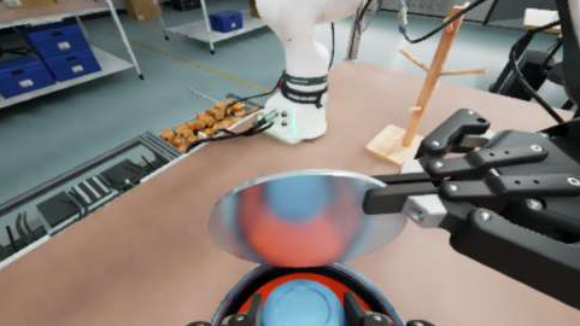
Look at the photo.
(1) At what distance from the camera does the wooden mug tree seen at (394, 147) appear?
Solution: 0.669 m.
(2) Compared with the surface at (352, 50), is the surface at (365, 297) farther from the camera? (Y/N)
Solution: N.
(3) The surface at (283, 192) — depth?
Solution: 0.138 m.
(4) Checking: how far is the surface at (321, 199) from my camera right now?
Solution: 0.145 m.
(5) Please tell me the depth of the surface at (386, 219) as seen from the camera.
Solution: 0.166 m.
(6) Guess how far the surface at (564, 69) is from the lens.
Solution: 0.247 m.
